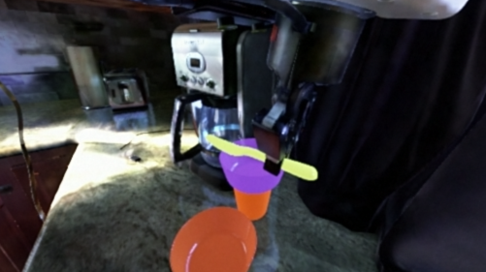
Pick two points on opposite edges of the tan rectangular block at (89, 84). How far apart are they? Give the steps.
True size ≈ 27.3 cm
Edges: (79, 46), (96, 106)
Size in the image = sqrt((96 - 79)^2 + (106 - 46)^2) = 62 px
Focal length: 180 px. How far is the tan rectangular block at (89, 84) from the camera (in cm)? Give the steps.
Depth = focal length * true size / size in the image = 180 * 27.3 / 62 = 79.3 cm
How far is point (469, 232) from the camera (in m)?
0.21
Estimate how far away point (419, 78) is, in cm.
29.7
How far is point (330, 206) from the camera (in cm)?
36.7
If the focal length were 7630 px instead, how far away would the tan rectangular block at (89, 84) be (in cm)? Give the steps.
Depth = focal length * true size / size in the image = 7630 * 27.3 / 62 = 3359.7 cm
